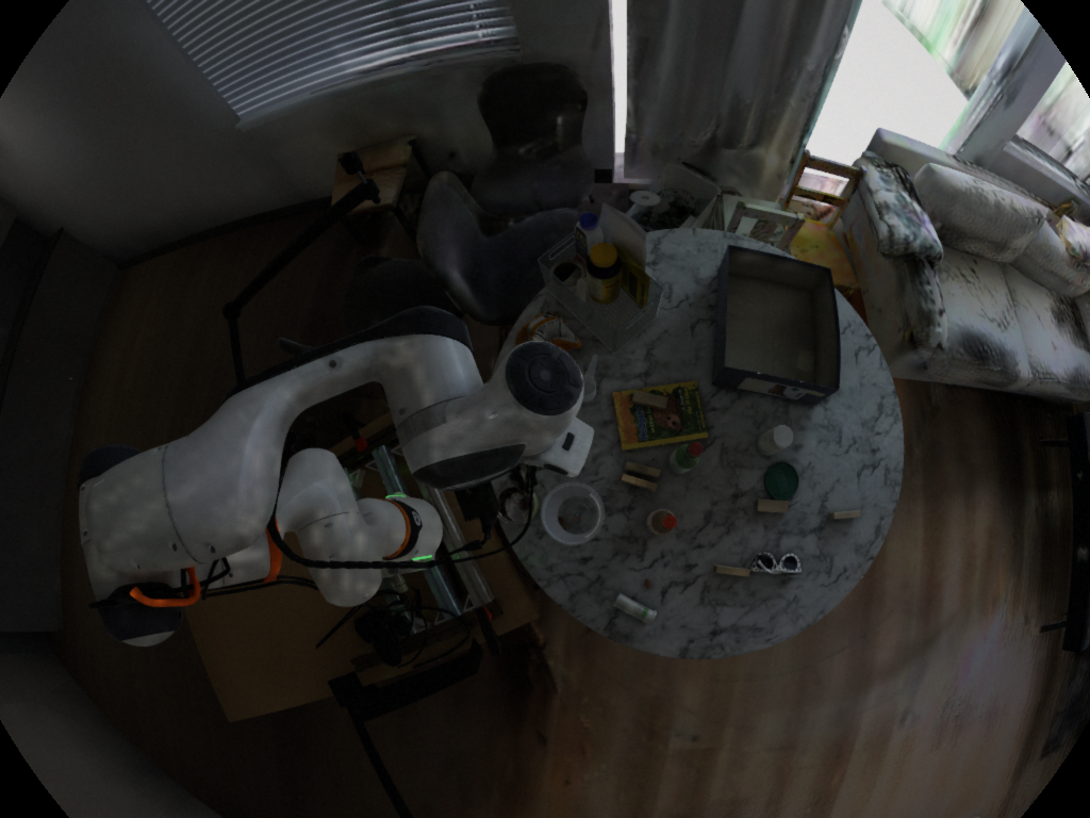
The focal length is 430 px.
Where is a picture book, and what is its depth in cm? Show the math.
Position in the image: (642, 429)
Opposite edges: (617, 421), (702, 408)
Size in the image = √((702 − 617)² + (421 − 408)²) = 86 px
True size ≈ 19.1 cm
Depth = focal length × true size / size in the image = 430 × 19.1 / 86 = 95.5 cm
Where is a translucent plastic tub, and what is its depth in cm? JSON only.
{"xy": [570, 503], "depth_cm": 89.8}
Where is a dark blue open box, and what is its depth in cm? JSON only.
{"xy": [801, 316], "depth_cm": 93.0}
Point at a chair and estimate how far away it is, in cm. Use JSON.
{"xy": [542, 124], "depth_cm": 149.1}
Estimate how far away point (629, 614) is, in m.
0.803
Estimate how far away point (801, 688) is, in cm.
128.9
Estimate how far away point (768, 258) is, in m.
0.880
